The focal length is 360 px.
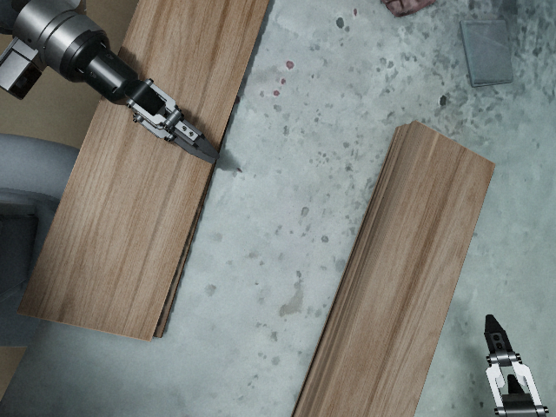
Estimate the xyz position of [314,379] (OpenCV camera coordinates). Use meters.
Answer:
(0.059, 0.279, 0.590)

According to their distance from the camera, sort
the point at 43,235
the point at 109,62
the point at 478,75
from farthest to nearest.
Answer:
the point at 43,235
the point at 478,75
the point at 109,62

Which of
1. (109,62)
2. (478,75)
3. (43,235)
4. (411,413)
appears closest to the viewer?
(109,62)

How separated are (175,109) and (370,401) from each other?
52.9 cm

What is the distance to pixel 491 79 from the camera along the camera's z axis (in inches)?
28.61

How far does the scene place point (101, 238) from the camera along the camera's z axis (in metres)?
0.516

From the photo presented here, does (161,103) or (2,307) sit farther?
(2,307)

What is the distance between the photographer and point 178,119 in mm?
424

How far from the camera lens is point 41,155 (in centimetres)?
94.9

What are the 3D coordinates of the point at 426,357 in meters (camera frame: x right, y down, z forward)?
(0.250, 0.251, 0.610)

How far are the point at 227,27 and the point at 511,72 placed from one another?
0.583 metres

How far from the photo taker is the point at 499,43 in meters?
0.734

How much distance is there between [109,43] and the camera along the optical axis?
0.431 metres

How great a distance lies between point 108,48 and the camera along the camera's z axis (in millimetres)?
426

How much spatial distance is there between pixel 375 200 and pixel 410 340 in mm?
241

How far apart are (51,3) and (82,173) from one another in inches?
8.39

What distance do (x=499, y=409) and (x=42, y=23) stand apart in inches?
23.49

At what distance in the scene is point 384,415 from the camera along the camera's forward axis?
587mm

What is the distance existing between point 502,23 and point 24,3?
82.5 centimetres

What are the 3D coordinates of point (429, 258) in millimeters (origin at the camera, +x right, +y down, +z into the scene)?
(259, 85, 617)

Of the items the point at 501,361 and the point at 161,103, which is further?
the point at 161,103

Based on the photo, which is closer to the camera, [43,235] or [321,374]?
[321,374]

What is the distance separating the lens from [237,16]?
0.576 m
